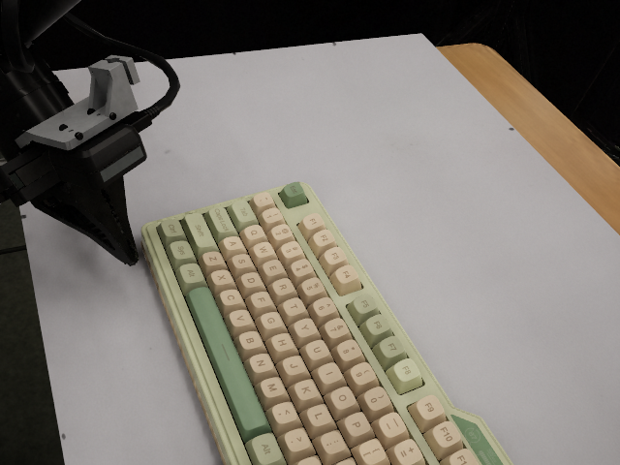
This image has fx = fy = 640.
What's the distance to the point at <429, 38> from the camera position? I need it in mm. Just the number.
1895
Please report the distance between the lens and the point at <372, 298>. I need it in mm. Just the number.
452
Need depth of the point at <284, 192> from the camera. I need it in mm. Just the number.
523
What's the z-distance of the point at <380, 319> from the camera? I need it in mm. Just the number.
441
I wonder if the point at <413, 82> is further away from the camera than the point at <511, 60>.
no
